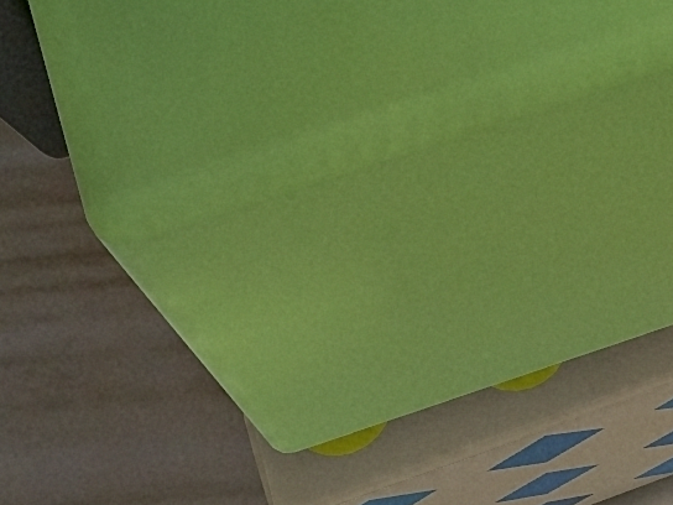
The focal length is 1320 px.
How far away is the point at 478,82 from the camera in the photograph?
2.61 inches

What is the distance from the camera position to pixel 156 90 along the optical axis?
2.71 inches

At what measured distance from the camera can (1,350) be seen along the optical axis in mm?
201

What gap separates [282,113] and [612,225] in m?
0.028

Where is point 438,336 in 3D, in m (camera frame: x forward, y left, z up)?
(0.095, -0.007, -0.006)

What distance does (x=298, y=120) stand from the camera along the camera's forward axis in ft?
0.220

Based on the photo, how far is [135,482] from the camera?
191 mm

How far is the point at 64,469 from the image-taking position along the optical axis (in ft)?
0.634

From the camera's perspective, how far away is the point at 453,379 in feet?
0.348

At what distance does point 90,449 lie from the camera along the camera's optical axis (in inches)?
7.62

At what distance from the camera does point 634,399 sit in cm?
12.7

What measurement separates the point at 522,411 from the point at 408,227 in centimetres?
5.5

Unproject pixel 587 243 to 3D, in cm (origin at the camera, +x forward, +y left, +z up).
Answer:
(8.7, -1.7, 0.1)

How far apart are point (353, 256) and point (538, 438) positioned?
2.29 inches

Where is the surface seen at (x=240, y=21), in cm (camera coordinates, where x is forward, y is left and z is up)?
(7.0, 0.5, 1.2)
